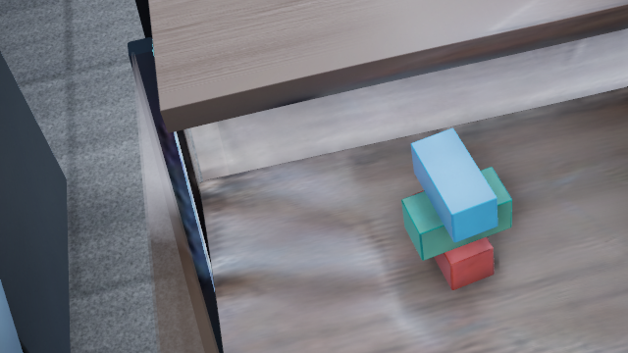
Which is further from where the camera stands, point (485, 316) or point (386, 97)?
point (386, 97)

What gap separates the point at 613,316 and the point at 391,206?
16.3 cm

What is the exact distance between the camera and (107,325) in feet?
5.054

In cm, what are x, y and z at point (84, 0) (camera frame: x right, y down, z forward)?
(-45.4, -34.9, 203.9)

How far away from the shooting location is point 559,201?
68.1 cm

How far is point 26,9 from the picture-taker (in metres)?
2.047

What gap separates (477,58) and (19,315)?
877 mm

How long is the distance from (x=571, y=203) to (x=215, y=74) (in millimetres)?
250

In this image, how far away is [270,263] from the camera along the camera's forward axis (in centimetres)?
68.2

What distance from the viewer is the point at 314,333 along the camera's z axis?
643 mm

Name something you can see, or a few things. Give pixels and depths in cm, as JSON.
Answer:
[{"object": "red cuboid", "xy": [463, 272], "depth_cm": 63.6}, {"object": "blue cuboid", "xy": [439, 155], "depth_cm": 60.8}]

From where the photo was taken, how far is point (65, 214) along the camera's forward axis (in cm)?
167.2

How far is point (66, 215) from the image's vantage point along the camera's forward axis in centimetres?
167.7

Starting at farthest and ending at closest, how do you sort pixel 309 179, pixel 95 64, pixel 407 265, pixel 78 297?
pixel 95 64
pixel 78 297
pixel 309 179
pixel 407 265

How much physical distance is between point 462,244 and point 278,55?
16.1cm

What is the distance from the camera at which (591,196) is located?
679 millimetres

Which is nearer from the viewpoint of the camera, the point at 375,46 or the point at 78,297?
the point at 375,46

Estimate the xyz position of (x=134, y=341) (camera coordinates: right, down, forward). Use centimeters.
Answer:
(-26.4, 24.3, 151.5)
